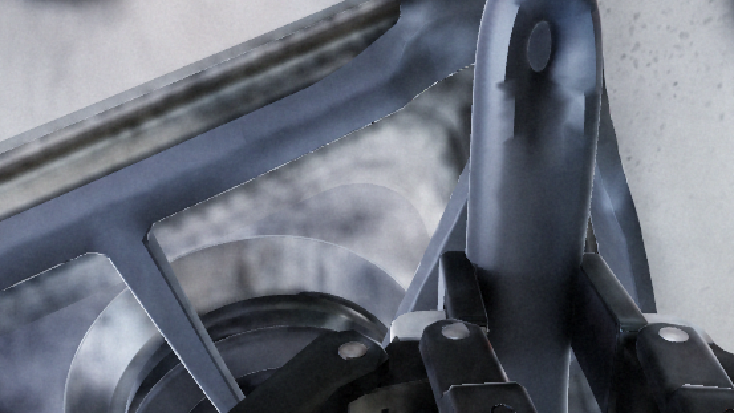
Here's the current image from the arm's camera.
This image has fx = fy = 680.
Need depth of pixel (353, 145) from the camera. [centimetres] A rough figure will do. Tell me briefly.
I'd say 26cm.
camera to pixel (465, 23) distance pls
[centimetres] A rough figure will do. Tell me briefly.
18cm or so.
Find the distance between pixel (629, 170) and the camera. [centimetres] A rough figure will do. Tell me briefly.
That's 26cm.
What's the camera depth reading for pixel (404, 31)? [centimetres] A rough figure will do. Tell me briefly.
It's roughly 18cm from the lens.
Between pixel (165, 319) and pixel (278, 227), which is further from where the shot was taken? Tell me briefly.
pixel (278, 227)
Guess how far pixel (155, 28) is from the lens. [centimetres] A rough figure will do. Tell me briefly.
Around 17cm.
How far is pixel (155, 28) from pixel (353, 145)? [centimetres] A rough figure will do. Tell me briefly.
Close to 10cm.
